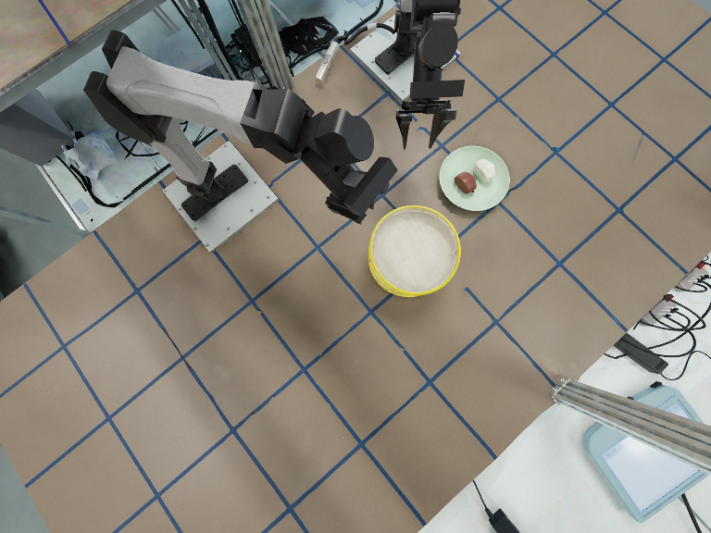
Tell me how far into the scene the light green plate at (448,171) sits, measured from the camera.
About 80.3 centimetres.
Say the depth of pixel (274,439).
The depth is 70.8 centimetres.
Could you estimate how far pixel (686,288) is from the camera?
I'd say 78.9 centimetres.
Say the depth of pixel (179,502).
Maybe 69.0 centimetres.
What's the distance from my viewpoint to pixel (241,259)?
78.7 centimetres from the camera.
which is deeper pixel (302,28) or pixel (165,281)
Pixel (302,28), I'd say.
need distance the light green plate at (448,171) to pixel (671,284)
Around 67.7 centimetres.
